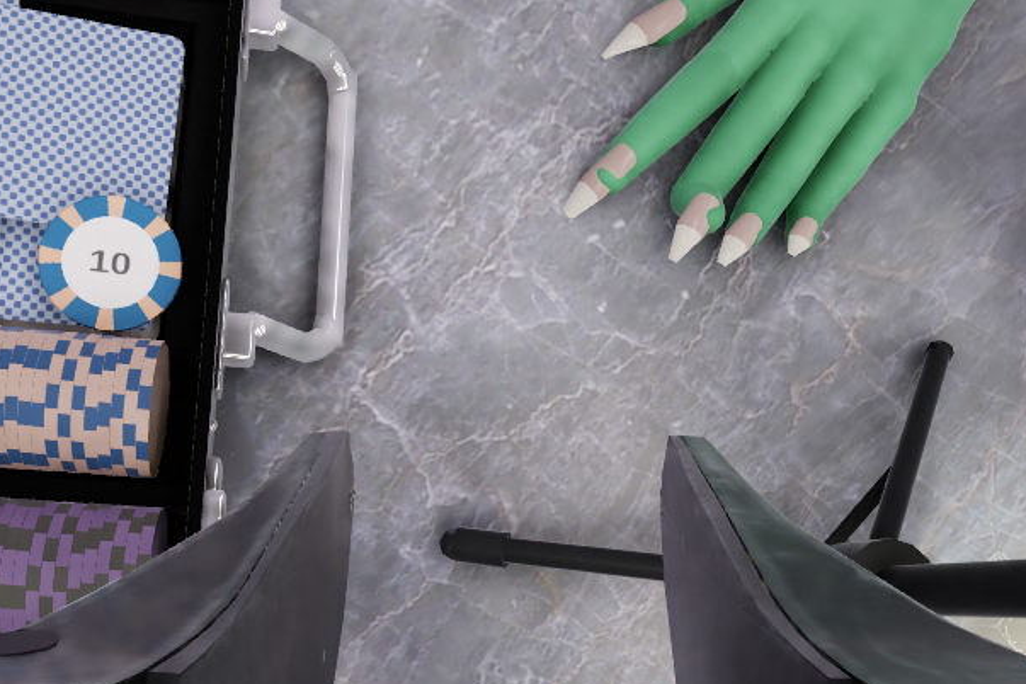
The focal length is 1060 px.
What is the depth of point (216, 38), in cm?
32.3
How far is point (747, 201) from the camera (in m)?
0.353
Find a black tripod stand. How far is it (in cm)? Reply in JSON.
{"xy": [1001, 589], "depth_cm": 23.2}
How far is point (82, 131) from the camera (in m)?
0.309
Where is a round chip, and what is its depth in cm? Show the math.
Location: (102, 283)
Endpoints: (37, 263), (182, 263)
Apparent size = 182 - 37 = 145 px
Physical size: about 3.9 cm
Distance = focal length * physical size / apparent size = 1060 * 3.9 / 145 = 28.5 cm
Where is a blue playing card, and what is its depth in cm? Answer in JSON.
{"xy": [65, 84], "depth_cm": 30.9}
